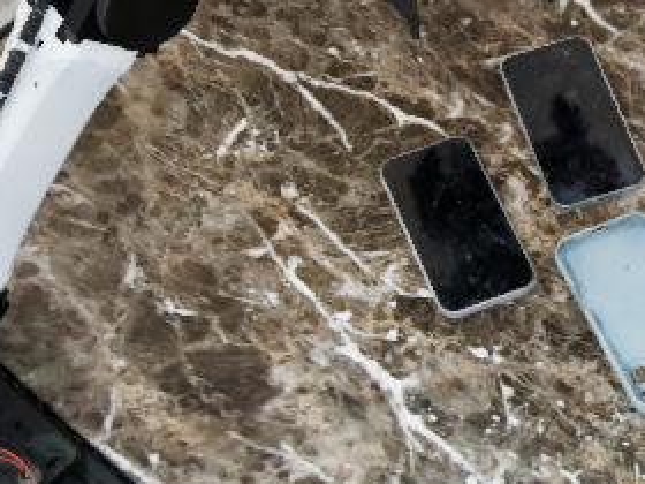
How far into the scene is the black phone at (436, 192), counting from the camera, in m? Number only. 1.25
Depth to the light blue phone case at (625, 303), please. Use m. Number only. 1.18
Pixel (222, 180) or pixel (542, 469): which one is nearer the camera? pixel (542, 469)
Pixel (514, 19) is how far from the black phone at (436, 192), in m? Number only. 0.18
